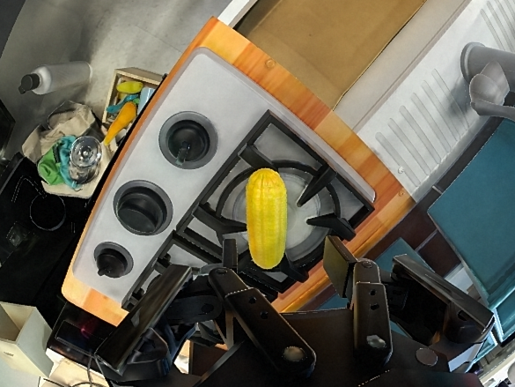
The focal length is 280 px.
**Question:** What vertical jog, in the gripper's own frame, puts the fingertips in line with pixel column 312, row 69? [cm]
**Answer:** 14.4 centimeters up

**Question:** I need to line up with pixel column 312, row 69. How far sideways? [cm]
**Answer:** 6.2 centimeters to the right

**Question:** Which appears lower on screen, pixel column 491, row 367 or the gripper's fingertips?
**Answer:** pixel column 491, row 367

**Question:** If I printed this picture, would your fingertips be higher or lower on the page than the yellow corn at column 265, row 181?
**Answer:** lower

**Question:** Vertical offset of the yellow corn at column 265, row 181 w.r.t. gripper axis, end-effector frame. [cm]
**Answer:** 3.6 centimeters up

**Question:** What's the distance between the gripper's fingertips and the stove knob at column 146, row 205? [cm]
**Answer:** 12.7 centimeters

